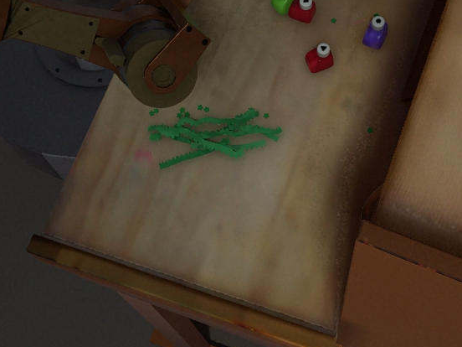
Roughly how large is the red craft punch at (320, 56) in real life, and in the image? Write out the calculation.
True span: about 3.2 cm
Opposite edges: (306, 62), (331, 53)
Span in pixels = sqrt((331 - 306)^2 + (62 - 53)^2) = 27 px
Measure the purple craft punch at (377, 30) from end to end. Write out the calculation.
True span: about 3.8 cm
Opposite edges: (369, 46), (384, 18)
Span in pixels = sqrt((384 - 369)^2 + (46 - 18)^2) = 32 px
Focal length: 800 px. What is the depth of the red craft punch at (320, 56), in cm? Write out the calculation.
Distance = focal length * true span / span in pixels = 800 * 3.2 / 27 = 94.8 cm
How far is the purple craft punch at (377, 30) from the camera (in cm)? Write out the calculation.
Distance = focal length * true span / span in pixels = 800 * 3.8 / 32 = 95.0 cm
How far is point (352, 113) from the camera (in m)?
0.955
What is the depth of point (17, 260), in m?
1.749
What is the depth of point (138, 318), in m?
1.681
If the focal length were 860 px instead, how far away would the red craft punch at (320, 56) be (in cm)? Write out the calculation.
Distance = focal length * true span / span in pixels = 860 * 3.2 / 27 = 101.9 cm
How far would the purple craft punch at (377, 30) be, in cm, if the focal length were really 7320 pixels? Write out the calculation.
Distance = focal length * true span / span in pixels = 7320 * 3.8 / 32 = 869.2 cm
